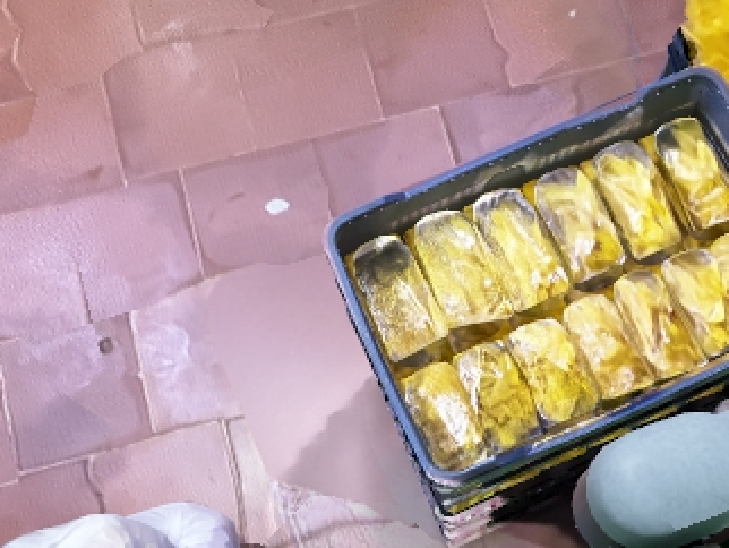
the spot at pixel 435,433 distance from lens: 1.86 metres
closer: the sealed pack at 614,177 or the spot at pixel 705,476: The spot at pixel 705,476
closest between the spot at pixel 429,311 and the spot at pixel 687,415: The spot at pixel 687,415
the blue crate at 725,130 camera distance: 1.97 metres
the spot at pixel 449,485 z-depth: 1.79 metres
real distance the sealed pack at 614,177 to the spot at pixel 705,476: 0.86 metres
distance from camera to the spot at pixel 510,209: 1.97 metres
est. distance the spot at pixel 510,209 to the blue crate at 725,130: 0.32 metres
